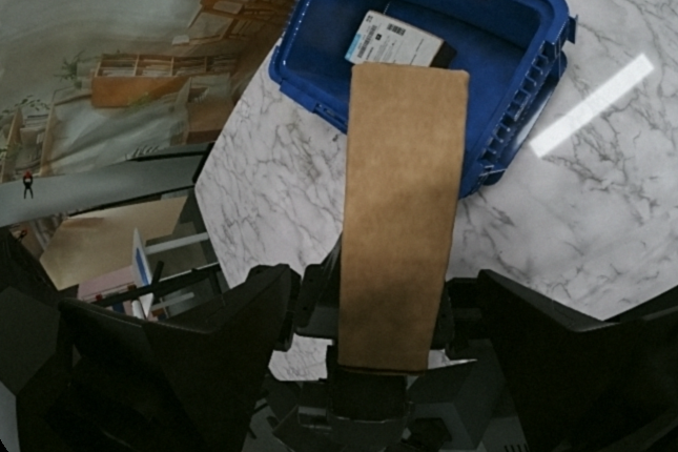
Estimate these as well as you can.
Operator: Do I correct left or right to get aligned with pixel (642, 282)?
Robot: For pixel (642, 282), it's right.
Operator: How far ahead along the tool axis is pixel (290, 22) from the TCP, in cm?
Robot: Around 27.2 cm to go.
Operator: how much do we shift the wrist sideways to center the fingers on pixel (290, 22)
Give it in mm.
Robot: About 98 mm left, I think.
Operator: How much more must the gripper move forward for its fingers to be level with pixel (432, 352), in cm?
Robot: Close to 24.5 cm.
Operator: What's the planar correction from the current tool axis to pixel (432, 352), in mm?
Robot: Move the gripper 105 mm right and 298 mm down.
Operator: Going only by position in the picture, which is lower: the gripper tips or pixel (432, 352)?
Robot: In the picture, pixel (432, 352) appears lower than the gripper tips.
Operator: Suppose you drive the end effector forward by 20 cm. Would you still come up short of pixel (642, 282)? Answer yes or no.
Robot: No.
